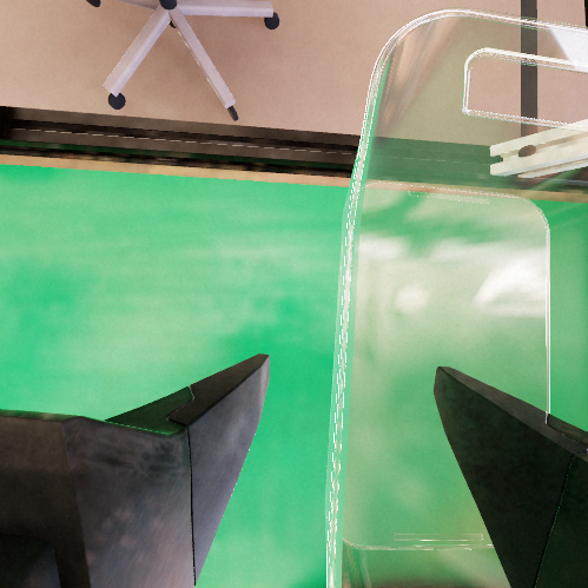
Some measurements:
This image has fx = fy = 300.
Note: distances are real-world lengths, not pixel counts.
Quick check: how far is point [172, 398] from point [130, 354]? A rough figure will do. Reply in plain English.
My estimate is 14cm.
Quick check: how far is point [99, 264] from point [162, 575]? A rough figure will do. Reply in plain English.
My estimate is 18cm.
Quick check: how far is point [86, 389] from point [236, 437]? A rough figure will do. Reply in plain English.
My estimate is 15cm.
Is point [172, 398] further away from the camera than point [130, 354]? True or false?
false
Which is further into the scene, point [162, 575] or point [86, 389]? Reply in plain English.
Point [86, 389], by depth.
